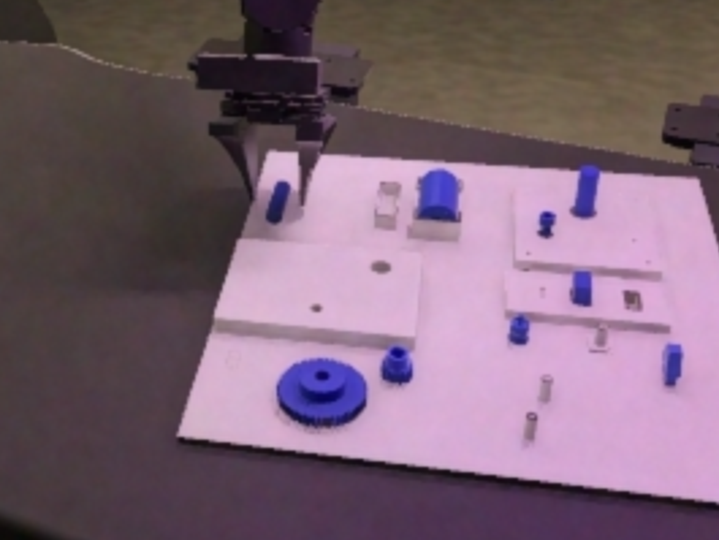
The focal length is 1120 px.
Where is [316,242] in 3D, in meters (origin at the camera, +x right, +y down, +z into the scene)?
(-0.037, -0.023, 0.947)

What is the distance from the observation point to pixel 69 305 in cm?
87.9

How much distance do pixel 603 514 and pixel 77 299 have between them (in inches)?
16.56

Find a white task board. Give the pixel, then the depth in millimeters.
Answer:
(484, 416), 790 millimeters

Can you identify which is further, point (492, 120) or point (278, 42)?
point (492, 120)

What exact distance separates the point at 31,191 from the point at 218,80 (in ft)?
0.946

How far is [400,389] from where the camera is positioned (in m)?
0.807

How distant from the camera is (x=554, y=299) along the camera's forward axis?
0.882m

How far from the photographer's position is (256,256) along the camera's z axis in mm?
906

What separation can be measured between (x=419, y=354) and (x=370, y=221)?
0.573 ft

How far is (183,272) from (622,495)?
0.377m

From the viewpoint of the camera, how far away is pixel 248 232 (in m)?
0.957

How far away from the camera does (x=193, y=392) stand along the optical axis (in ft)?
2.609

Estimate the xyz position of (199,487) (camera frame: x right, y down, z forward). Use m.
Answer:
(-0.104, 0.141, 0.733)

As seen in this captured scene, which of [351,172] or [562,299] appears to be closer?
[562,299]

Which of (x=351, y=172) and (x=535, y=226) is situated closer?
(x=535, y=226)

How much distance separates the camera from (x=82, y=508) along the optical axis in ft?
2.327

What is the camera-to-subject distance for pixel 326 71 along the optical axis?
47.84 inches
